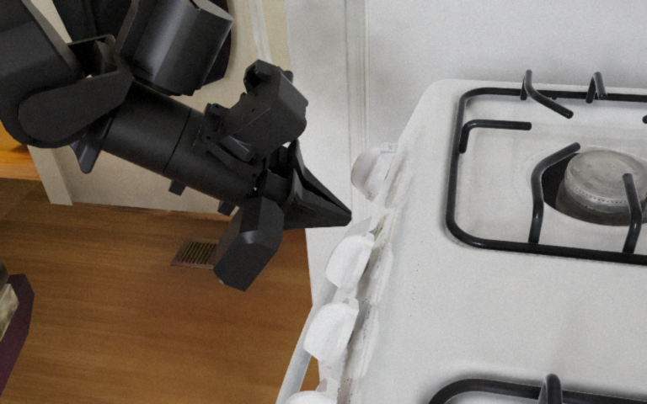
the stove knob at <332, 332>, width
Give it in millimetres. 30 mm
Out of the burner grate at <597, 255> and the oven knob at <376, 167>, which is closer in? the burner grate
Using depth, how far is the oven knob at <376, 167> from the burner grate at <597, 255>? Give it in millimetres. 220 mm
Determine the length of the stove knob at <332, 332>. Give it in millimetres. 48 mm
